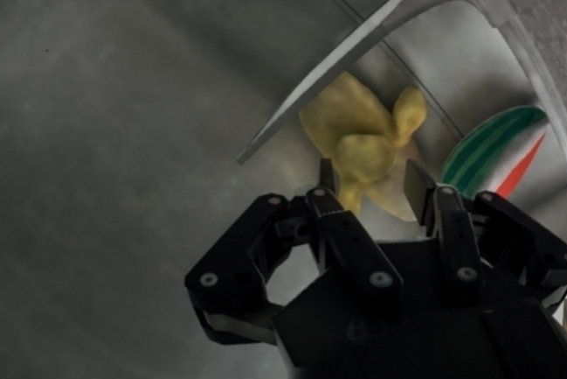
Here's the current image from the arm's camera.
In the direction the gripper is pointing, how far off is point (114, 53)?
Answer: roughly 2.8 cm
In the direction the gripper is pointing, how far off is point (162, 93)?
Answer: roughly 2.9 cm
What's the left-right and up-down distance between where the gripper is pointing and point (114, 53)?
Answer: 16.5 cm left, 7.6 cm up
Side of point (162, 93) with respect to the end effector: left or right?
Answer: left
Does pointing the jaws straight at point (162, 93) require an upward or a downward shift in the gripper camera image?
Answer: up
